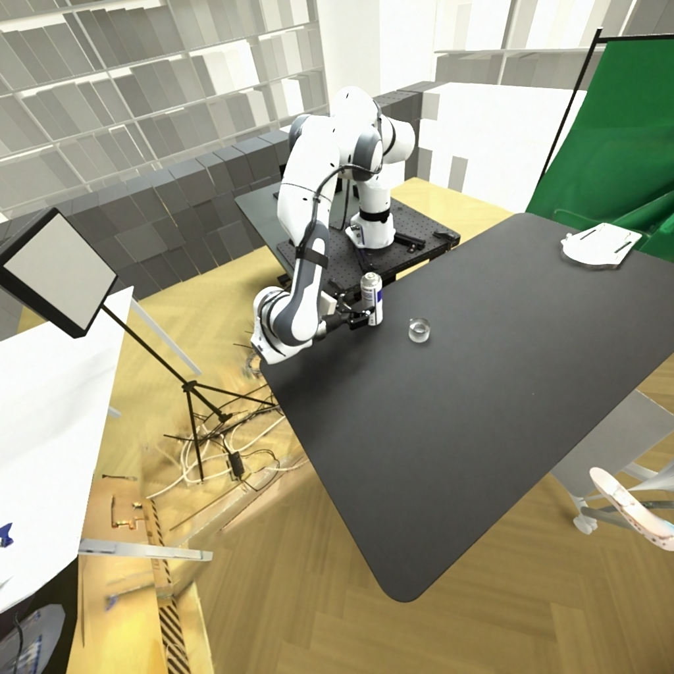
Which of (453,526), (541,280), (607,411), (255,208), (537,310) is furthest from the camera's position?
(255,208)

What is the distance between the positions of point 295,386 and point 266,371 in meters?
0.11

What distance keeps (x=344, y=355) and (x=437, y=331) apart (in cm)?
29.6

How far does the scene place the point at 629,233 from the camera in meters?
0.95

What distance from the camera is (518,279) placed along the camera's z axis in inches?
37.56

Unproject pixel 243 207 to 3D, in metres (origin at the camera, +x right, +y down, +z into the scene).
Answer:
(-0.547, -0.759, 1.622)

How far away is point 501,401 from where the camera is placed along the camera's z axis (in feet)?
2.27

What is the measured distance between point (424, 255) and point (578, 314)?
0.53m

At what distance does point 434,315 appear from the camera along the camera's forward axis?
0.90 metres

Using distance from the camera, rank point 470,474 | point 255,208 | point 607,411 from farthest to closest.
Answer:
point 255,208 > point 607,411 > point 470,474

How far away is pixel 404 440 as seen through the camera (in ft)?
2.19

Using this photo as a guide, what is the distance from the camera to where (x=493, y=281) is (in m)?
0.96

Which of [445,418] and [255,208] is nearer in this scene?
[445,418]

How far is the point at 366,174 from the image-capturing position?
61.5 cm

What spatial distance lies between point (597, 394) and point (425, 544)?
21.47 inches

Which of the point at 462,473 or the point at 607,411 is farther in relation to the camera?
the point at 607,411

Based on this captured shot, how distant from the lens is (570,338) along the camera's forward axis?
780mm

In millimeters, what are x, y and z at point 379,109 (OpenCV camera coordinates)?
(104, -557, 681)

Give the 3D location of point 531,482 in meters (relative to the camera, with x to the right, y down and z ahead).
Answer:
(0.404, 0.301, 0.577)

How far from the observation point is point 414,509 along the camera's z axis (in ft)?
1.89

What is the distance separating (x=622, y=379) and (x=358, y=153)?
2.724 ft

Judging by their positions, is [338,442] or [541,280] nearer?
[338,442]

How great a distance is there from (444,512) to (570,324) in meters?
0.66
